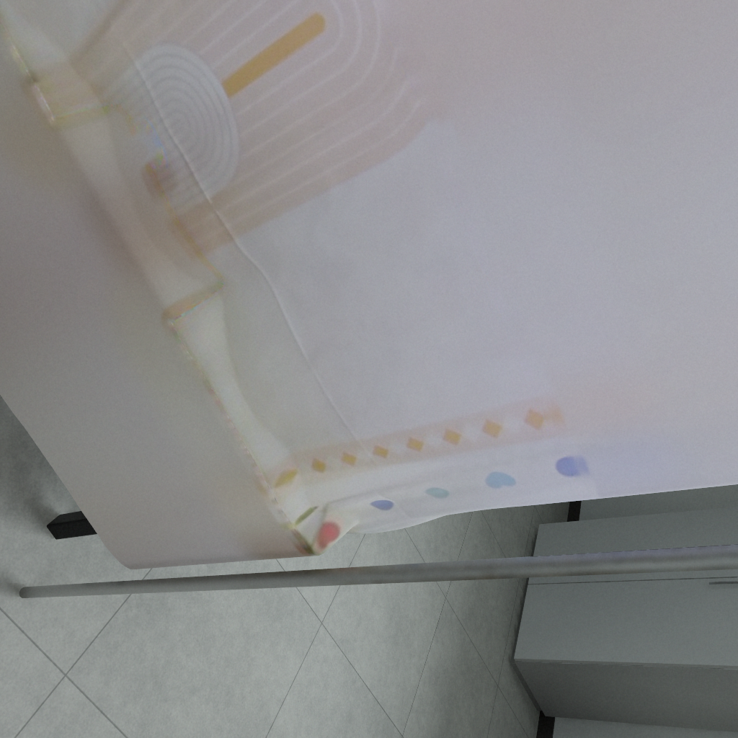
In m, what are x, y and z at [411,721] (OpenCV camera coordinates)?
(0.154, 1.288, 2.216)

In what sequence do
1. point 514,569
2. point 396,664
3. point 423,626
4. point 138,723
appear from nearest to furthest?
point 514,569 < point 138,723 < point 396,664 < point 423,626

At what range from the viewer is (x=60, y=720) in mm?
1238

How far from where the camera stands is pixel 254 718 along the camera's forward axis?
164.0 centimetres

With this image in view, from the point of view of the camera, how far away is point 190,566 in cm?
158.0

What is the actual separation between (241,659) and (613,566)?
1.335 metres

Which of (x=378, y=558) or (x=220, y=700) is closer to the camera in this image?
(x=220, y=700)

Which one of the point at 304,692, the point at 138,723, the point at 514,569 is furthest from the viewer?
the point at 304,692

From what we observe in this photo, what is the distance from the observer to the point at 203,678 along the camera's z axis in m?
1.537

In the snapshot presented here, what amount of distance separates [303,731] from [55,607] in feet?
2.885

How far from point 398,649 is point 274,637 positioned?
26.66 inches

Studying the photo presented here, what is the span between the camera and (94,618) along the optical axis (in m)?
1.341

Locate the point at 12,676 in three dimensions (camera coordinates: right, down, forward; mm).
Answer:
(-697, 601, 1185)

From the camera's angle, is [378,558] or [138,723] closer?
[138,723]

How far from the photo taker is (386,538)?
2347mm

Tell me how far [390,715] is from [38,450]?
1.533m

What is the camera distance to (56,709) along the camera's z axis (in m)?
1.237

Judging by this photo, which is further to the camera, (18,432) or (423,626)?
(423,626)

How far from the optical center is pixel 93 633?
4.372 feet

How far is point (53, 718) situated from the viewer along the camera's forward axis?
1.228m

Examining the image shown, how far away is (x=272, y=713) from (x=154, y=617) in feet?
1.630

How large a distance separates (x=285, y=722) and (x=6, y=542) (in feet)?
3.160

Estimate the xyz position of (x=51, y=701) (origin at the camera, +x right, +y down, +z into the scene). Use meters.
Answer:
(-0.646, 0.677, 1.232)
